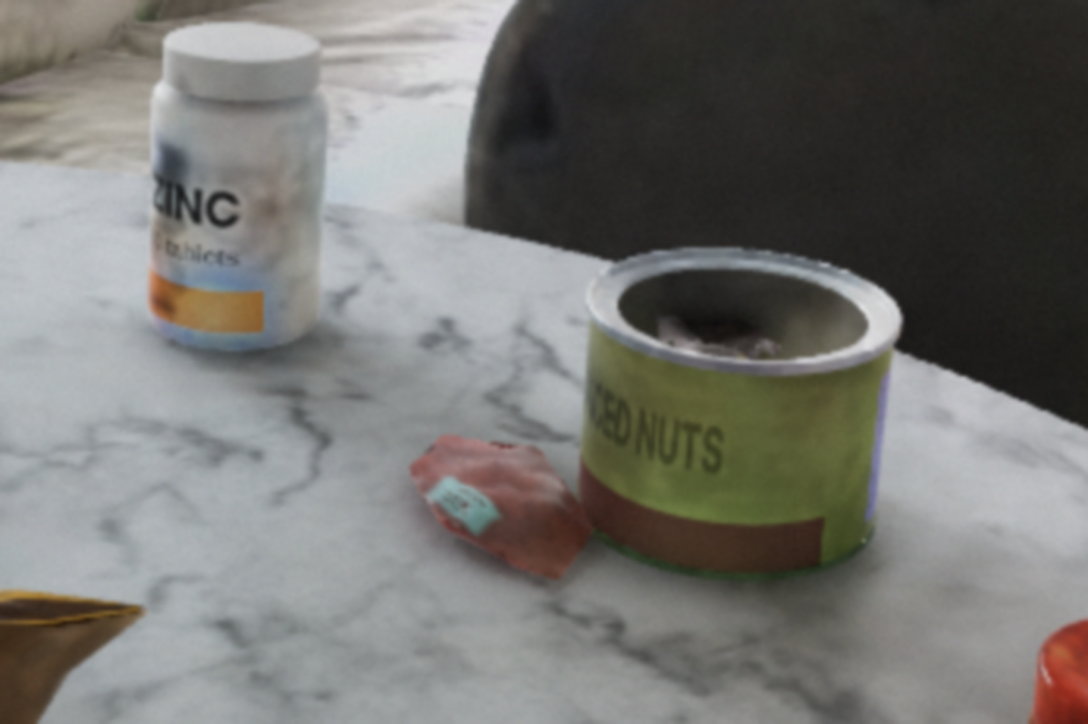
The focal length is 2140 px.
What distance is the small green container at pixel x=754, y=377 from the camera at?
545 mm

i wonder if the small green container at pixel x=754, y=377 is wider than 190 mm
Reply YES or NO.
NO

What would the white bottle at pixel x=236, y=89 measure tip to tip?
103 mm

